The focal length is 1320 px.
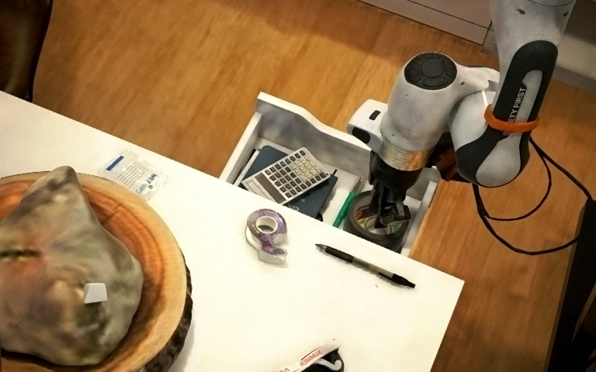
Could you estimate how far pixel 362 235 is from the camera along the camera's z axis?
2048 millimetres

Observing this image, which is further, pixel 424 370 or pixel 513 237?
pixel 513 237

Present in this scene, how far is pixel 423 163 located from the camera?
1913 mm

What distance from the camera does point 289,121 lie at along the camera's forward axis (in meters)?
2.140

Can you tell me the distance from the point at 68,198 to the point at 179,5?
1.499 metres

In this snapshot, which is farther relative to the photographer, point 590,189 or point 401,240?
point 590,189

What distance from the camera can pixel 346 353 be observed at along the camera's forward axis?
1681 mm

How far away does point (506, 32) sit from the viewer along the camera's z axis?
1683 millimetres

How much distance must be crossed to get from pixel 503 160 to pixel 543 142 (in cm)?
120.6

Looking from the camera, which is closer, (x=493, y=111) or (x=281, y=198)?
(x=493, y=111)

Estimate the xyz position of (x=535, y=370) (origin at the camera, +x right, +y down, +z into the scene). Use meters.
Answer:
(0.467, 0.365, 2.595)

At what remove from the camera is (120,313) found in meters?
1.556

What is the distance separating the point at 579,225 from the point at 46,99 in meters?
1.150

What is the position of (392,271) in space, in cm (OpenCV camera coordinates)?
(12.7, 11.5, 176.8)

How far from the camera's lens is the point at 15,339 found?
4.978 feet

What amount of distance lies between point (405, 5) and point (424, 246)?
0.646 m

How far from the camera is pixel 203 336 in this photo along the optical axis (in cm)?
166.3
